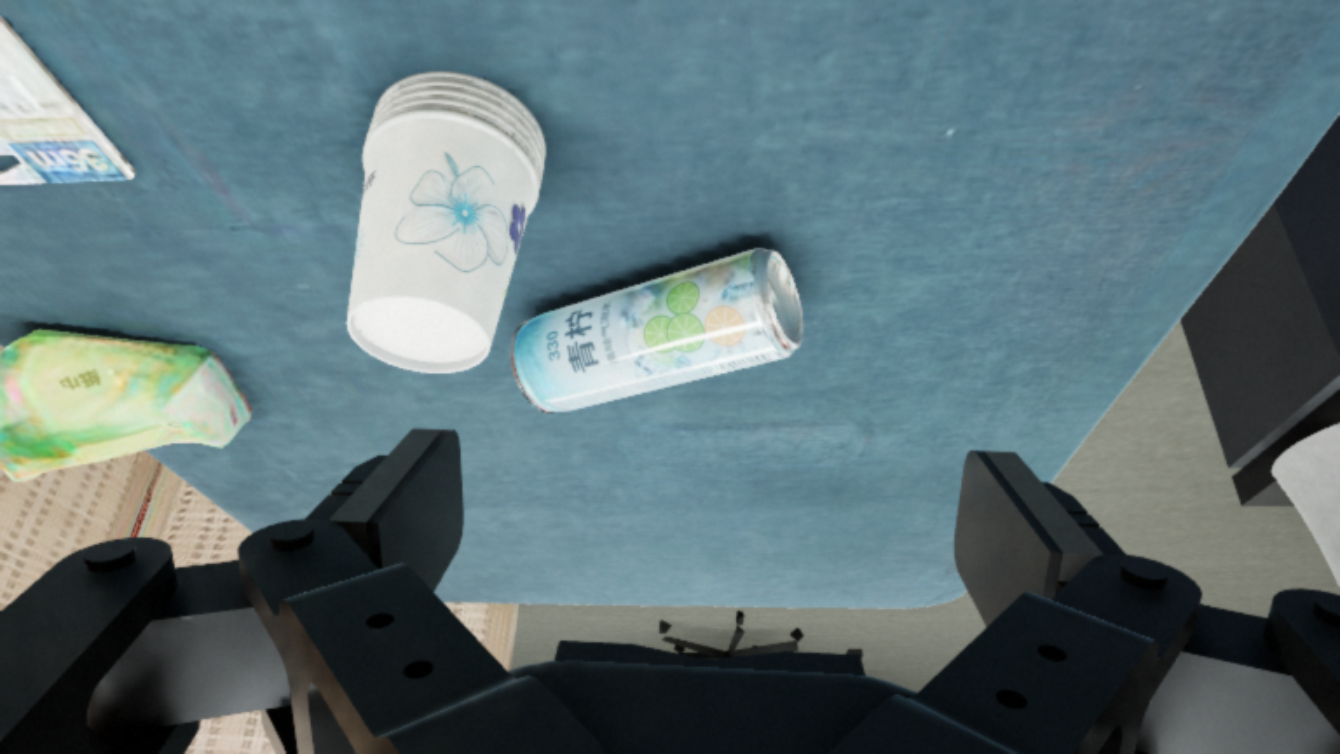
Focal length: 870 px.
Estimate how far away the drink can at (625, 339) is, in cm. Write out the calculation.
Real size ≈ 15.5 cm
Edge pixels: (511, 368), (799, 296)
Size in pixels = √((799 − 511)² + (368 − 296)²) = 297 px
Distance from the camera = focal length × real size / size in pixels = 870 × 15.5 / 297 = 45.4 cm
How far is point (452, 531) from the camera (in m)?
0.15
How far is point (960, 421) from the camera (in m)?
0.59
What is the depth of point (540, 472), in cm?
67.8
